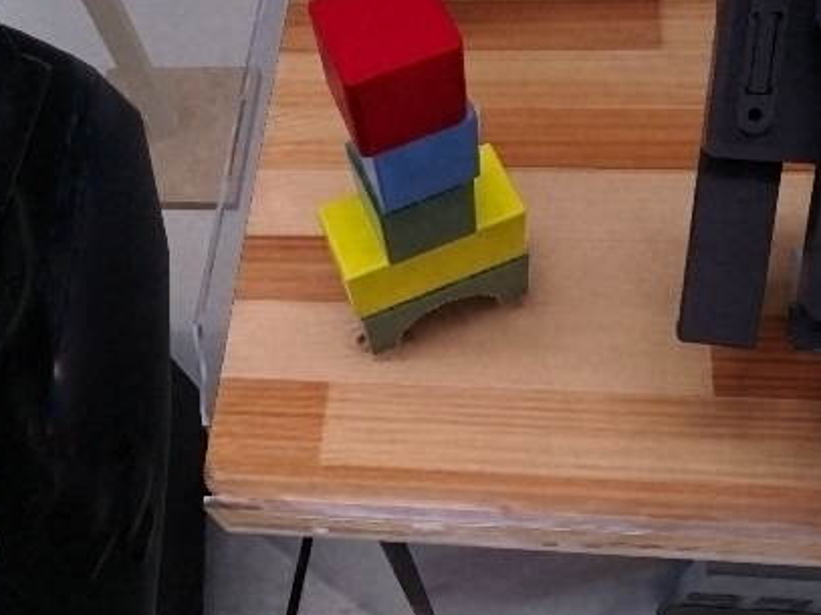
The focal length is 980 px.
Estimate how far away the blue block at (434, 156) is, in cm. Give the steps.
Real size ≈ 3.2 cm
Edges: (373, 189), (477, 133)
Size in pixels = √((477 - 373)² + (189 - 133)²) = 118 px
Depth = focal length × real size / size in pixels = 980 × 3.2 / 118 = 26.6 cm
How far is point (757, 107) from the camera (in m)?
0.24
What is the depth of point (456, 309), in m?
0.35
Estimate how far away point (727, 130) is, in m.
0.25
